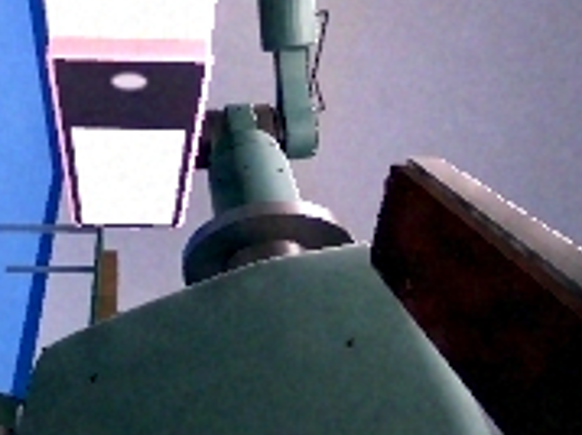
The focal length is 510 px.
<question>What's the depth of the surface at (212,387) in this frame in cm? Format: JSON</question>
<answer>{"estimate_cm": 35.7}</answer>
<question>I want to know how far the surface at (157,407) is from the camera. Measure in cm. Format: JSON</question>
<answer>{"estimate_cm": 34.9}</answer>
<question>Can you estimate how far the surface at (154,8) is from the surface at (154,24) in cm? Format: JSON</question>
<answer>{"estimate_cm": 0.5}</answer>
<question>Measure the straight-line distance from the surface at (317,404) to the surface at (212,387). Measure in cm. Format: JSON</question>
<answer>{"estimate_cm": 6.7}</answer>
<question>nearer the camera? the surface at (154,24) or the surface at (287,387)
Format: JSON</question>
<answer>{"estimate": "surface at (154,24)"}</answer>
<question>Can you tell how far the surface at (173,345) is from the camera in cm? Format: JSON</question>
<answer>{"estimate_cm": 37.8}</answer>
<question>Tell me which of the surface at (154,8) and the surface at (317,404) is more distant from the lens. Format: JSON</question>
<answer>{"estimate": "surface at (317,404)"}</answer>
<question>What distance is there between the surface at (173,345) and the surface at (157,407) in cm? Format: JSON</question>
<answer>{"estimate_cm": 4.6}</answer>
